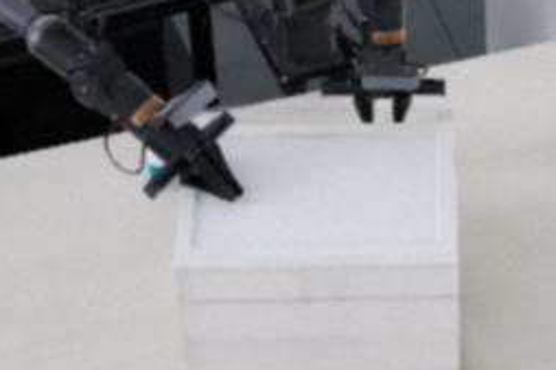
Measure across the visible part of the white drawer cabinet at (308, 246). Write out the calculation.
Real size ~ 35.0 cm
Edges: (175, 248), (457, 244)
Size in the image = sqrt((457 - 175)**2 + (248 - 244)**2) = 282 px
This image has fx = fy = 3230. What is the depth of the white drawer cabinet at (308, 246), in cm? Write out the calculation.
Distance from the camera = focal length * real size / size in the image = 3230 * 35.0 / 282 = 400.9 cm
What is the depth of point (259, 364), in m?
4.141
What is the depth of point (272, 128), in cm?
418.1
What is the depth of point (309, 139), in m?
4.171
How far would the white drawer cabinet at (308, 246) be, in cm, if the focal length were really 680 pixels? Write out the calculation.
Distance from the camera = focal length * real size / size in the image = 680 * 35.0 / 282 = 84.4 cm
